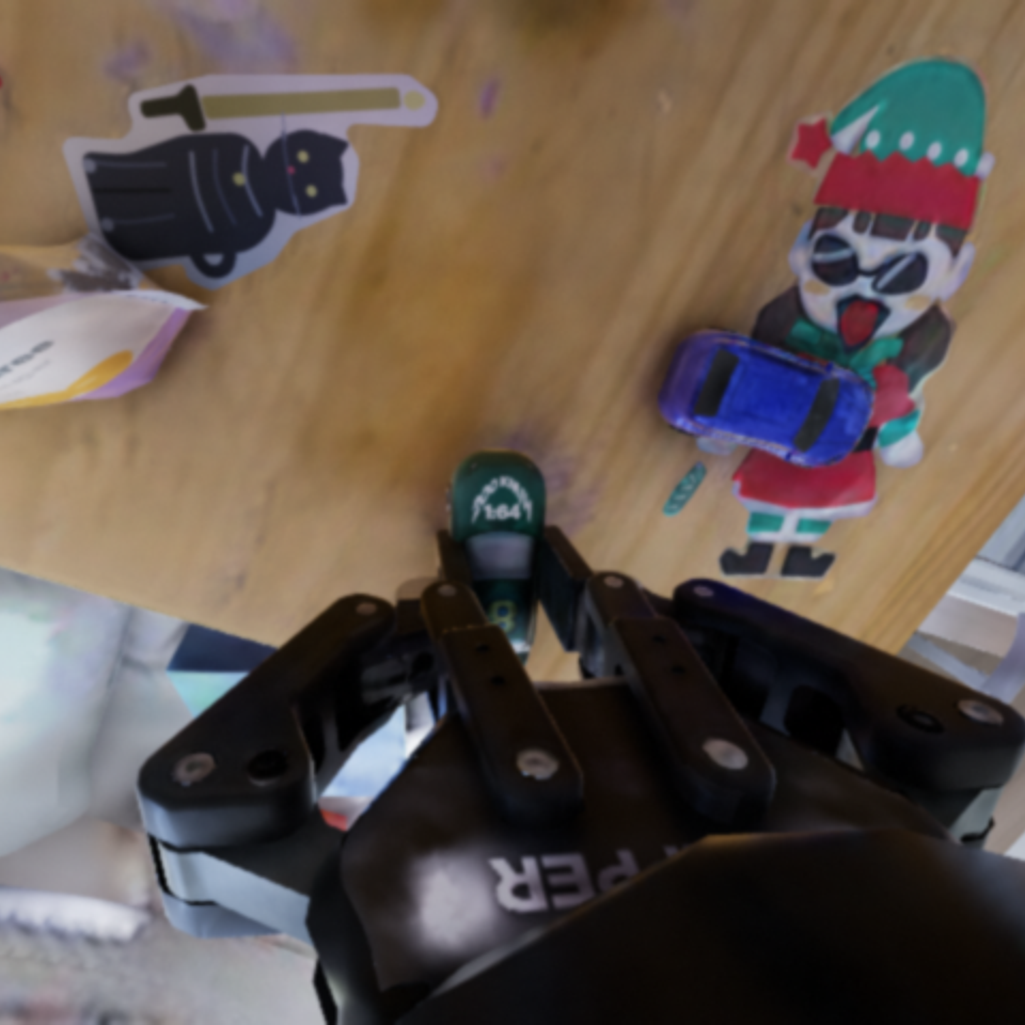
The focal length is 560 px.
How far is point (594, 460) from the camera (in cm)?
19.2
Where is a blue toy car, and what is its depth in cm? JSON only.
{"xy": [810, 423], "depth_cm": 17.1}
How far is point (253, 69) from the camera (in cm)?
14.2
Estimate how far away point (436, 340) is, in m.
0.17
